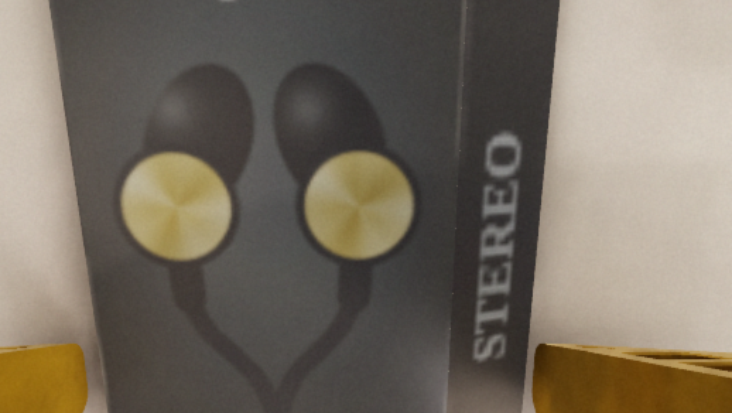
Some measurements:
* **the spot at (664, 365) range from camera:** 0.052m
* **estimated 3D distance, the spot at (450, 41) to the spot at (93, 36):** 0.061m
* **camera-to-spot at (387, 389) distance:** 0.083m
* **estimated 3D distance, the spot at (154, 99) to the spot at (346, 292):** 0.049m
